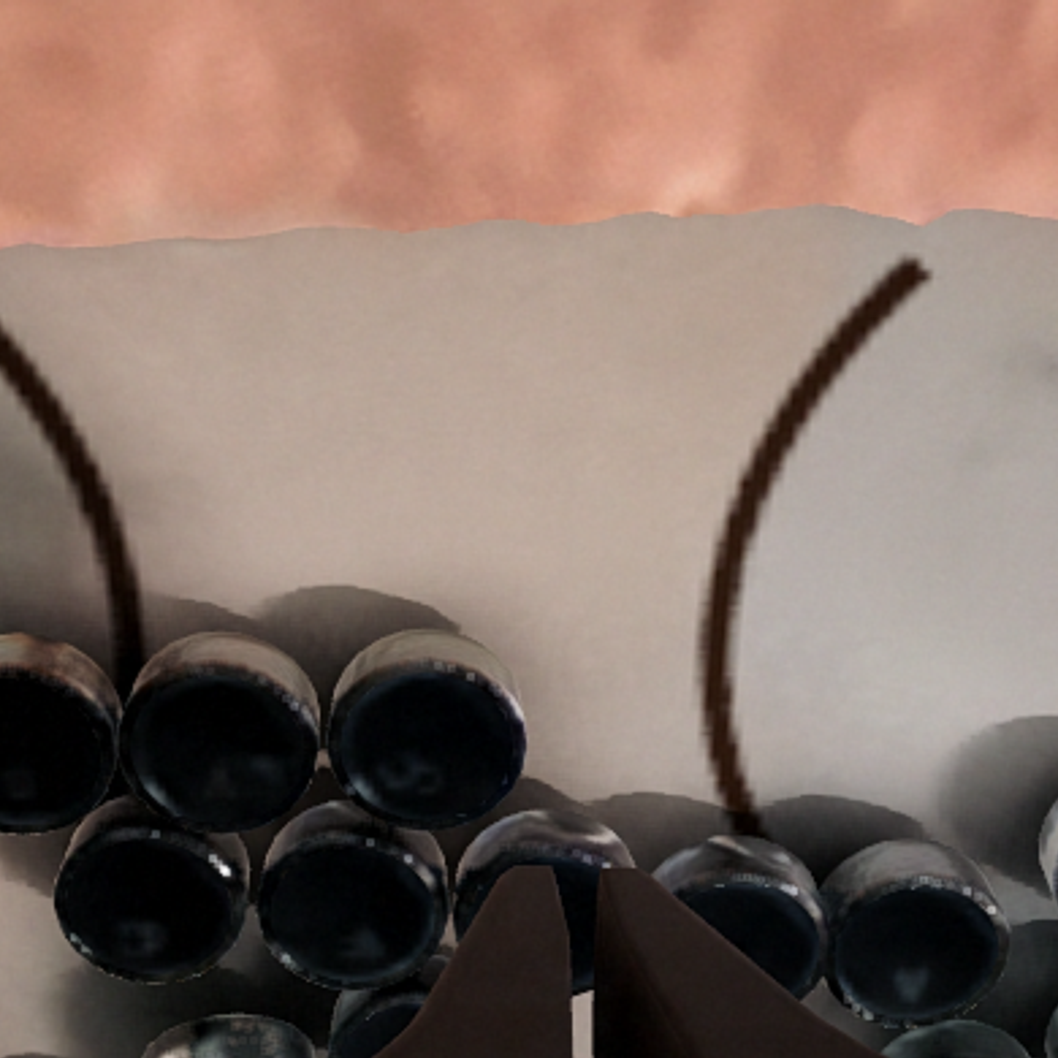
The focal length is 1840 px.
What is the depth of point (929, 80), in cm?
13.7
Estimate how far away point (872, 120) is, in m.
0.14
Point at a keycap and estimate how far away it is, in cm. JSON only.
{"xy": [937, 934], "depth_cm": 16.2}
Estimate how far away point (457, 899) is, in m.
0.16
